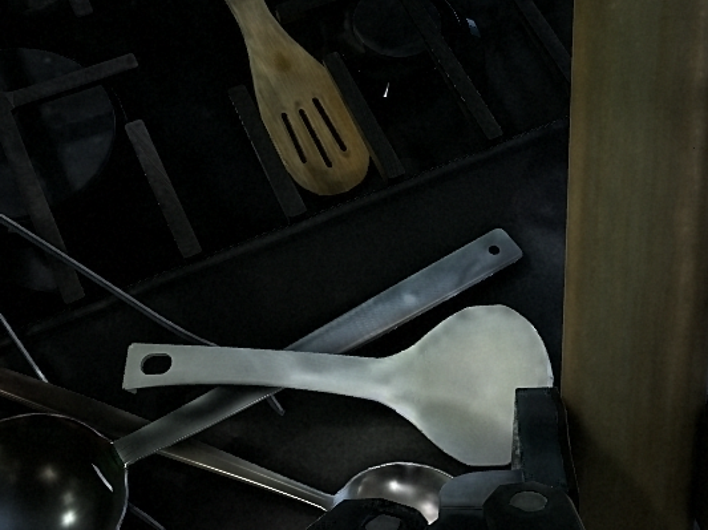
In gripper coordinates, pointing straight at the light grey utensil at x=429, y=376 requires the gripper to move down.
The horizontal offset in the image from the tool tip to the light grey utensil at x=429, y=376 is 41 mm left.
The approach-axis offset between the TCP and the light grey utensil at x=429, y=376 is 276 mm.
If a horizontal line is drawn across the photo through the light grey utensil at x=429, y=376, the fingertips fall below it.
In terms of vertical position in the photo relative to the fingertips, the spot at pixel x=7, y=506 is further down.
